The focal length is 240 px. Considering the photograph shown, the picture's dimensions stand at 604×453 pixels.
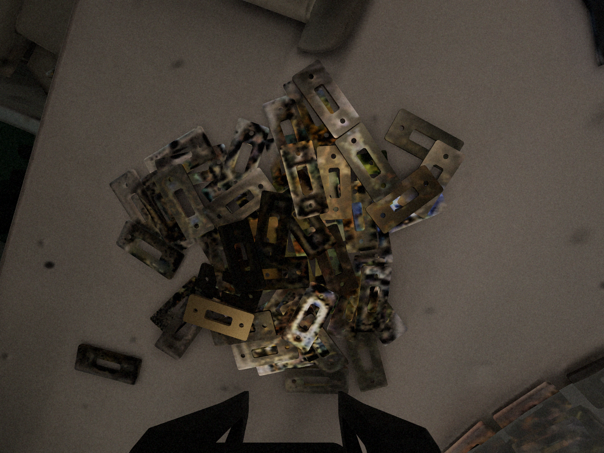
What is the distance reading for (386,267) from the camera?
0.525ft

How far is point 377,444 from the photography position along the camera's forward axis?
3.22 inches

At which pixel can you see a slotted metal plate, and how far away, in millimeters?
(327, 389), 176 millimeters

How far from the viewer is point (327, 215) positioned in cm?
15.4

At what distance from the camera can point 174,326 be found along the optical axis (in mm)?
169

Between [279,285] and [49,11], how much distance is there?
755 millimetres

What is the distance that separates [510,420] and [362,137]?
0.226 metres

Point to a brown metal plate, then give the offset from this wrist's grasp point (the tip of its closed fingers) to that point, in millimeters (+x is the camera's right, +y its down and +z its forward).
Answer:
[435, 187], offset (89, -133, 1)

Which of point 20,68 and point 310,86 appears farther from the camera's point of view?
point 20,68

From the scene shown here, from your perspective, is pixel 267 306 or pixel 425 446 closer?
pixel 425 446

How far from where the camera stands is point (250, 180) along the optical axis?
15.2 centimetres

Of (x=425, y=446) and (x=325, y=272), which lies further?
(x=325, y=272)

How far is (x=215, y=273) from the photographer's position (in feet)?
0.538

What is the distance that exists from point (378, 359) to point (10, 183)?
89.1cm

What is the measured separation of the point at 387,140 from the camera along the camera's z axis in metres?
0.153

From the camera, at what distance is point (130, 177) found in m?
0.156

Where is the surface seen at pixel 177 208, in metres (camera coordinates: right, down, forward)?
(-0.081, -0.011, 0.156)

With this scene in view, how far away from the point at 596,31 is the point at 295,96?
0.597 ft

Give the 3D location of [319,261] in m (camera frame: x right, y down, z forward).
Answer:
(0.011, 0.022, 0.156)
